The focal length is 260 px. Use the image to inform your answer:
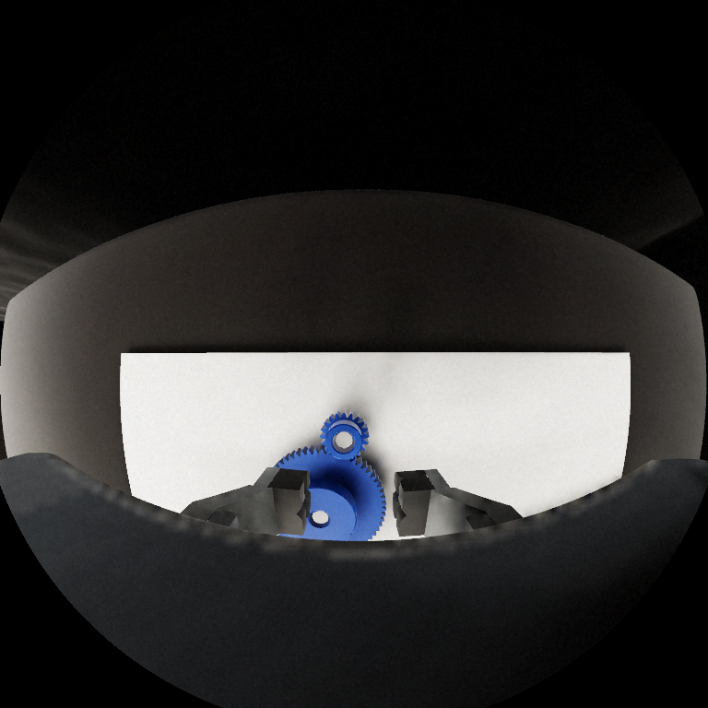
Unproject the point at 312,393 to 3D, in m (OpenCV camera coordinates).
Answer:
(-0.020, 0.019, 0.125)

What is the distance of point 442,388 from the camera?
125 mm

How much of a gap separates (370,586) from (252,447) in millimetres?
114

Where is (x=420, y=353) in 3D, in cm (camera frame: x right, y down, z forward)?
(3.3, 0.0, 12.7)

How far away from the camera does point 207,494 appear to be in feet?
0.391

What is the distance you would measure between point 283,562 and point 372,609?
0.57 inches

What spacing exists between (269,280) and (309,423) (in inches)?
3.18

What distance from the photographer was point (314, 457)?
11.2cm

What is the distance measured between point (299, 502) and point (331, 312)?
0.095m

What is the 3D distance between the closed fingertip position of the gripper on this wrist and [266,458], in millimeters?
58

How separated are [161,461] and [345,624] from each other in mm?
161

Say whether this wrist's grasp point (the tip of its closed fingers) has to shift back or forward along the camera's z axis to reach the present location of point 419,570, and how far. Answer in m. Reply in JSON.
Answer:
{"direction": "back", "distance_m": 0.059}

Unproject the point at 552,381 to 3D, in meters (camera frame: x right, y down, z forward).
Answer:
(0.121, 0.016, 0.125)

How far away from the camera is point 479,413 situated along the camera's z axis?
0.124 metres

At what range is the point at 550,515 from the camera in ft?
0.106

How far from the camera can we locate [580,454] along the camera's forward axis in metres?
0.120

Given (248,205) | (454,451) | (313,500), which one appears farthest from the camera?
(248,205)

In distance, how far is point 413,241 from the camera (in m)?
0.139

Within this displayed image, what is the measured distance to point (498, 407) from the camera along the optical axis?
0.124 metres

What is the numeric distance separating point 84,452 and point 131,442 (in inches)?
3.49

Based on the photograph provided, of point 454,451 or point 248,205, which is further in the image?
point 248,205

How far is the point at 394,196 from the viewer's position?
143mm

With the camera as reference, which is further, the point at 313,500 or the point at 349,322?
the point at 349,322

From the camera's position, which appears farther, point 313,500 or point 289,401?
point 289,401

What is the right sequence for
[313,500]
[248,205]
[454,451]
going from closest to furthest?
1. [313,500]
2. [454,451]
3. [248,205]

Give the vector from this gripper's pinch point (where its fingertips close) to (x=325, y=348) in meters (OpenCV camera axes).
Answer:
(-0.014, -0.051, 0.048)

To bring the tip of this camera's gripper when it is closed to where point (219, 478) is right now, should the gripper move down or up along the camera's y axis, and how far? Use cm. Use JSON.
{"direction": "down", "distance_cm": 2.2}
